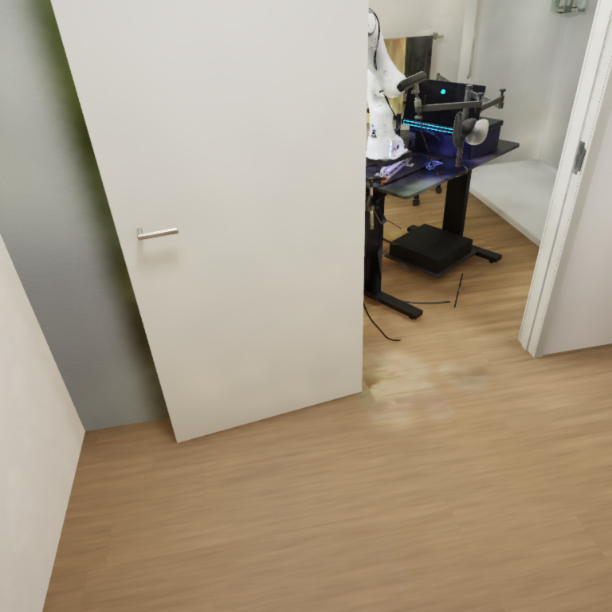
The distance from the camera to pixel column 335, row 580 is 1.55 m.
The camera is separated from pixel column 338, row 449 by 1.98 m.
Of pixel column 602, row 308 and pixel column 388, row 502, the one farther from the camera is pixel column 602, row 308.
Going straight from pixel column 163, row 146 to pixel column 602, row 308 covers 2.01 m.
The image puts pixel column 427, row 492 at a depth of 1.79 m.
